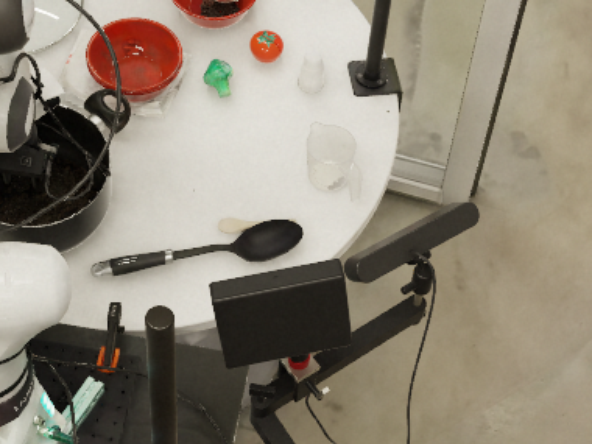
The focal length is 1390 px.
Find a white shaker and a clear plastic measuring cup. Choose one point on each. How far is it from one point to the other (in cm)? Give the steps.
White shaker: pixel (307, 75), depth: about 237.9 cm
Clear plastic measuring cup: pixel (326, 139), depth: about 230.0 cm
Gap across the image: about 12.5 cm
Depth gap = 237.9 - 230.0 = 7.9 cm
Distance = sqrt(gap across the image^2 + depth gap^2) = sqrt(12.5^2 + 7.9^2) = 14.8 cm
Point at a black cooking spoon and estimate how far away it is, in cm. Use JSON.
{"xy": [264, 239], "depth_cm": 224.3}
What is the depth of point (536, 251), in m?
3.161
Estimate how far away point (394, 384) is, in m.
2.964
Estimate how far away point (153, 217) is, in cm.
225.9
